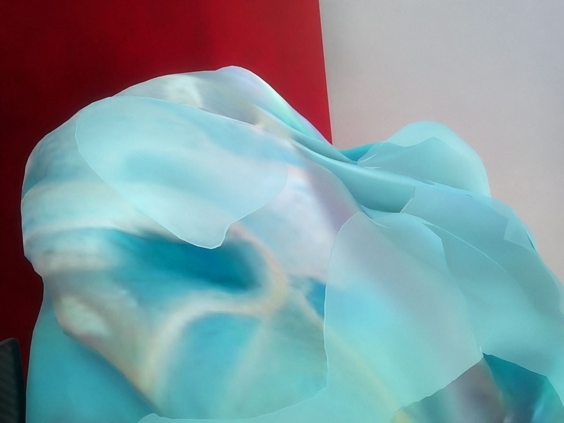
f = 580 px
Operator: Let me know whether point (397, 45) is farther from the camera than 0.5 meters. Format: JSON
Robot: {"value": false}
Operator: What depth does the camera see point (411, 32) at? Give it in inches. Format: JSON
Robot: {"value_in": 12.6}
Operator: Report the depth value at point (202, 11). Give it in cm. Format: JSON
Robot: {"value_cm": 23.5}
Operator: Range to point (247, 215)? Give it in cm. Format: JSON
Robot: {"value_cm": 8.6}
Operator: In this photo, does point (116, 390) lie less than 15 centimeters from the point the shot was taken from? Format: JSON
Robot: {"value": true}
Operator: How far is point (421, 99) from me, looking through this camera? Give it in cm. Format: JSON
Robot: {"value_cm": 33.3}
